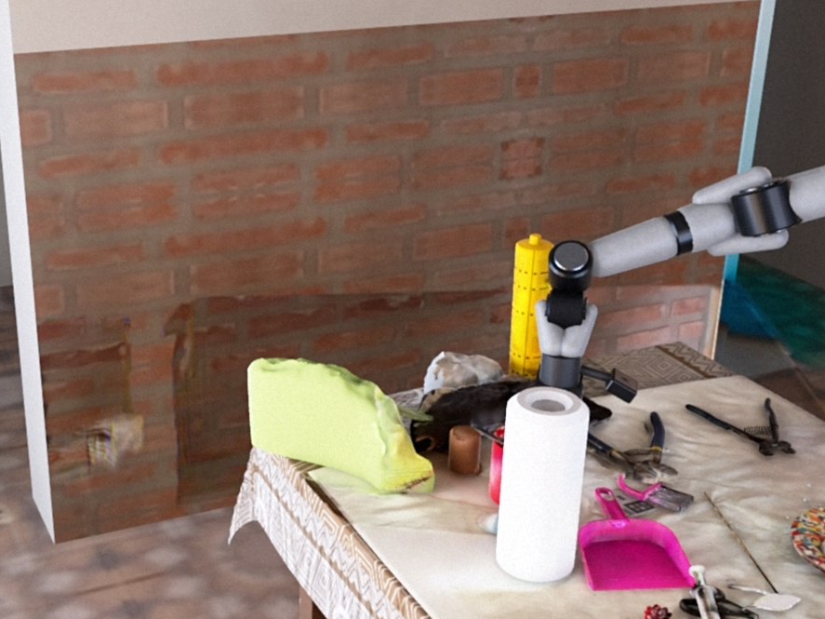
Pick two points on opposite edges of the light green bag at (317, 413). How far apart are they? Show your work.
True size ≈ 26.1 cm
Opposite edges: (249, 390), (412, 446)
Size in pixels = √((412 - 249)² + (446 - 390)²) = 172 px
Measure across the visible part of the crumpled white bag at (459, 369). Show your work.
True size ≈ 11.6 cm
Opposite edges: (427, 373), (499, 365)
Size in pixels = √((499 - 427)² + (373 - 365)²) = 72 px
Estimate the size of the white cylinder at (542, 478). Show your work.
True size ≈ 24.3 cm
Opposite edges: (535, 581), (549, 387)
Size in pixels = √((549 - 535)² + (581 - 387)²) = 195 px
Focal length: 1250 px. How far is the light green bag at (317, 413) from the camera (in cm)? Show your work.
Depth = focal length · true size / size in pixels = 1250 · 26.1 / 172 = 189.7 cm
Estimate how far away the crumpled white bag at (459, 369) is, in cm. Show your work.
Depth = focal length · true size / size in pixels = 1250 · 11.6 / 72 = 201.4 cm
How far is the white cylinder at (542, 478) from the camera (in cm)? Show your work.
Depth = focal length · true size / size in pixels = 1250 · 24.3 / 195 = 155.8 cm
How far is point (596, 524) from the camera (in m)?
1.637
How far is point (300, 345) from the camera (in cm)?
314.8
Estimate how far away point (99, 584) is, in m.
2.921
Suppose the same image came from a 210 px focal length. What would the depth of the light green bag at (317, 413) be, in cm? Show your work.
Depth = focal length · true size / size in pixels = 210 · 26.1 / 172 = 31.9 cm
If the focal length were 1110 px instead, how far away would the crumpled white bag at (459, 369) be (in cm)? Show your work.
Depth = focal length · true size / size in pixels = 1110 · 11.6 / 72 = 178.8 cm
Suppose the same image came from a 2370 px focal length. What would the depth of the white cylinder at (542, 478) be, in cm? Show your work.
Depth = focal length · true size / size in pixels = 2370 · 24.3 / 195 = 295.3 cm
